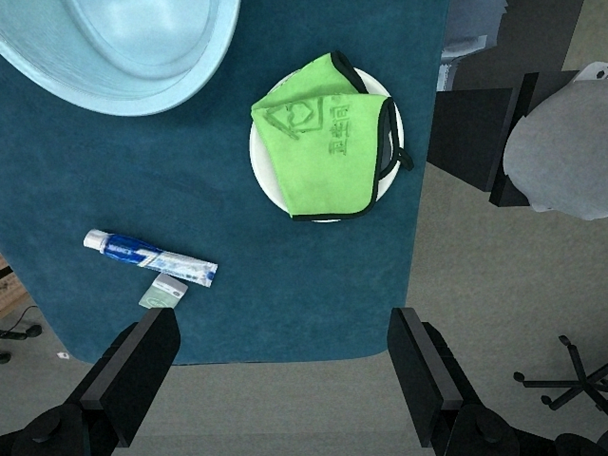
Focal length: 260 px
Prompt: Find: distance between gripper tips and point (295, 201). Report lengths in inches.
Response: 10.9

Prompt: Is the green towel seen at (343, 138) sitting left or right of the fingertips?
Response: right

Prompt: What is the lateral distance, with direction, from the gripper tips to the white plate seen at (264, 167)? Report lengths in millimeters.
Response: left: 47

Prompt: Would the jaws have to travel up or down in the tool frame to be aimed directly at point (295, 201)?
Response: down

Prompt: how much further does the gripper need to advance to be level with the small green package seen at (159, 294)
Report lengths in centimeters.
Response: 28.2

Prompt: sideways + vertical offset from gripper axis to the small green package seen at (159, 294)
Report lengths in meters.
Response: left: 0.244 / down: 0.219

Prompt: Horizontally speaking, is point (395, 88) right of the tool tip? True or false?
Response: True

